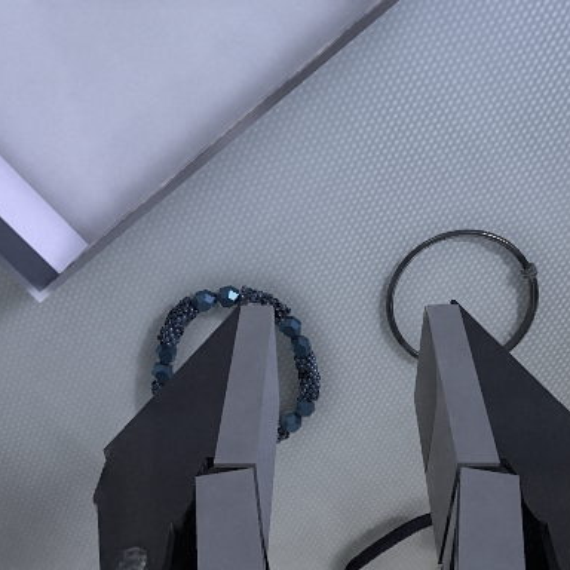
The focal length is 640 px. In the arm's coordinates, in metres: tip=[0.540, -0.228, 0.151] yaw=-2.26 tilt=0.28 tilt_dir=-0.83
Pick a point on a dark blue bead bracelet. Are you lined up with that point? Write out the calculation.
Dark blue bead bracelet: at (287, 426)
Spot straight below the gripper: (330, 235)
Error right in the picture ≈ -0.015 m
Error up in the picture ≈ -0.068 m
Picture right, in the arm's axes = (cos(yaw), sin(yaw)) = (cos(-2.26), sin(-2.26)) = (-0.636, -0.772)
Picture up, in the arm's axes = (-sin(yaw), cos(yaw)) = (0.772, -0.636)
Move = error right * picture right + error up * picture up = -0.015 * (-0.636, -0.772) + (-0.068) * (0.772, -0.636) = (-0.043, 0.055) m
Goal = tip + move = (0.540, -0.228) + (-0.043, 0.055) = (0.497, -0.173) m
Distance to move = sqrt((-0.043)^2 + 0.055^2) = 0.070 m
Lined up (within 0.02 m)? 0.070 >= 0.02, so no
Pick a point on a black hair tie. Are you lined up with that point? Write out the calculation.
Black hair tie: at (371, 552)
Spot straight below the gripper: (330, 235)
Error right in the picture ≈ 0.017 m
Error up in the picture ≈ -0.122 m
Picture right, in the arm's axes = (cos(yaw), sin(yaw)) = (cos(-2.26), sin(-2.26)) = (-0.636, -0.772)
Picture up, in the arm's axes = (-sin(yaw), cos(yaw)) = (0.772, -0.636)
Move = error right * picture right + error up * picture up = 0.017 * (-0.636, -0.772) + (-0.122) * (0.772, -0.636) = (-0.105, 0.064) m
Goal = tip + move = (0.540, -0.228) + (-0.105, 0.064) = (0.435, -0.164) m
Distance to move = sqrt((-0.105)^2 + 0.064^2) = 0.123 m
Lined up (within 0.02 m)? 0.123 >= 0.02, so no
